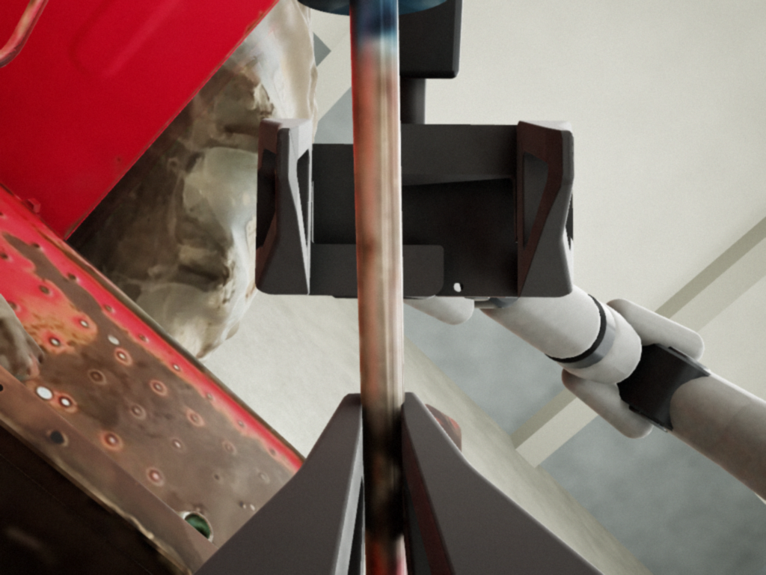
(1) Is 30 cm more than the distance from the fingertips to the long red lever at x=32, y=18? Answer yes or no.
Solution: no
